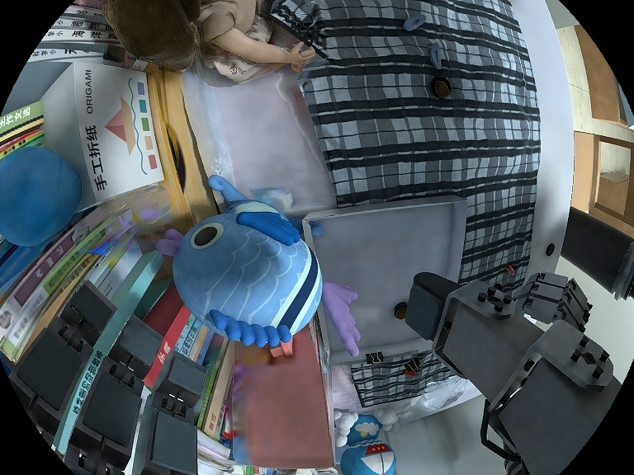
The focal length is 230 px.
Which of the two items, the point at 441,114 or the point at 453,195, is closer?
the point at 441,114

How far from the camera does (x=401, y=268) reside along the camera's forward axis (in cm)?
34.5

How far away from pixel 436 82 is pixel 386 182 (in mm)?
161

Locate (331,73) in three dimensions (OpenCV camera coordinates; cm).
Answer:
(1.7, -18.9, 22.3)

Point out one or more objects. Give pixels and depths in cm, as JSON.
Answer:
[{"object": "upright book", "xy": [222, 379], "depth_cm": 27.7}, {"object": "white origami package", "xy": [104, 148], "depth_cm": 11.9}, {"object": "blue plush toy", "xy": [239, 251], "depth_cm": 15.9}, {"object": "clear plastic bag", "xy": [447, 393], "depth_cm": 49.6}]

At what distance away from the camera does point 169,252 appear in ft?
0.549

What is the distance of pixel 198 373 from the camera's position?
11.1 cm

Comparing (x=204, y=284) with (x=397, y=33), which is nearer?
(x=204, y=284)

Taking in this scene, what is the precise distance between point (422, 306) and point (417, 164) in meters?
0.239

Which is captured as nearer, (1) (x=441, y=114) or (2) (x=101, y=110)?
(2) (x=101, y=110)

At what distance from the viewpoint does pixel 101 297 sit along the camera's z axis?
3.37 inches

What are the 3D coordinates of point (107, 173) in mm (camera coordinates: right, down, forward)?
(-162, -50, 125)

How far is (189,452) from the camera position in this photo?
0.064m

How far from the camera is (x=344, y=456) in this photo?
1.419ft

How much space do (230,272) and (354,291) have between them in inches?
6.07

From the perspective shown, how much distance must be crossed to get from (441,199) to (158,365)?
36.8 cm

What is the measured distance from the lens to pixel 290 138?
27.3 cm

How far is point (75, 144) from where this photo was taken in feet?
0.310
